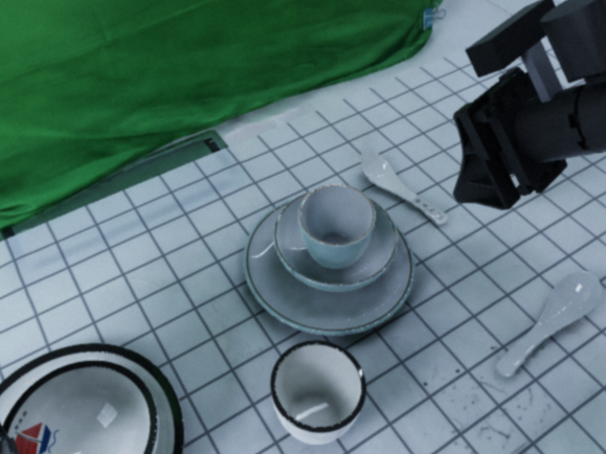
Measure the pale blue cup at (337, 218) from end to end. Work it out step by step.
Real size ≈ 8.5 cm
Opposite edges: (337, 184), (337, 268)
Apparent size = 268 - 184 = 84 px
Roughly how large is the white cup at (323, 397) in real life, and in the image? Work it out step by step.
Real size ≈ 7.7 cm
Opposite edges: (281, 355), (351, 425)
Apparent size = √((351 - 281)² + (425 - 355)²) = 99 px
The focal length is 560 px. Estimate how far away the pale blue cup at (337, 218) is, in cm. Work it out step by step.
Depth = focal length · real size / apparent size = 560 · 8.5 / 84 = 56.7 cm
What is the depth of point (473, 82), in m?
0.820
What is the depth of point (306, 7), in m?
0.706
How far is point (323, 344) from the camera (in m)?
0.469
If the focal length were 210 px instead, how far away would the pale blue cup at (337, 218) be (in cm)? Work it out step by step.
Depth = focal length · real size / apparent size = 210 · 8.5 / 84 = 21.2 cm
